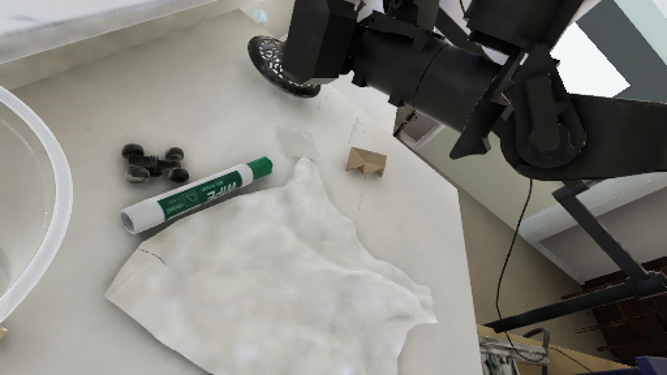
1. Which is closest to the camera between the green white marker at (146, 216) and the white crumpled paper towel at (269, 274)? Reply in plain English.
That would be the green white marker.
2. Can you tell if the translucent flat square at (300, 139) is more than 100 millimeters away from the camera?
Yes
3. Going by depth from the camera, is pixel (315, 63) the nearer one relative to pixel (312, 146)?
Yes
